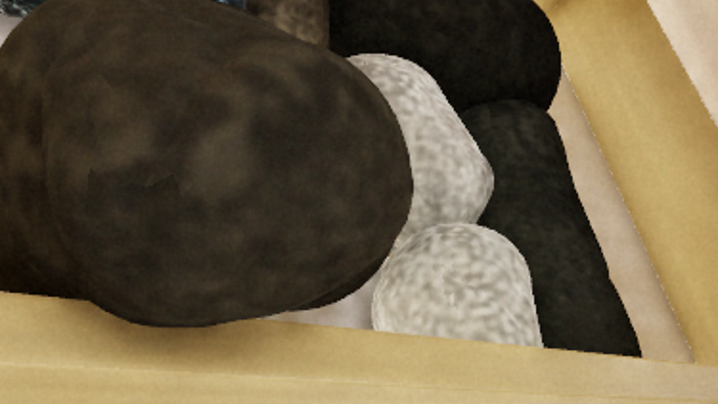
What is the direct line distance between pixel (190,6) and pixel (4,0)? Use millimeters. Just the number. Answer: 150
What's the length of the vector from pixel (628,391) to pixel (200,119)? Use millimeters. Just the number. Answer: 150
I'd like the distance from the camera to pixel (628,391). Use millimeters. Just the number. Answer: 206
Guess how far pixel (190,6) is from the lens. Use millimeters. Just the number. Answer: 136
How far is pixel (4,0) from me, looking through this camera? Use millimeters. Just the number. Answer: 255
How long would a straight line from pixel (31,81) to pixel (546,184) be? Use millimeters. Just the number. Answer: 230
